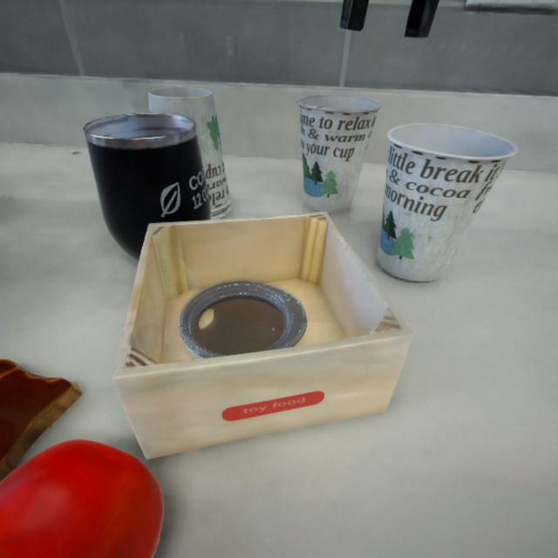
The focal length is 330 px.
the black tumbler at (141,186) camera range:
23.6 cm.
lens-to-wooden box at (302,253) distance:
27.1 cm.
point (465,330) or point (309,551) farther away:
Point (465,330).
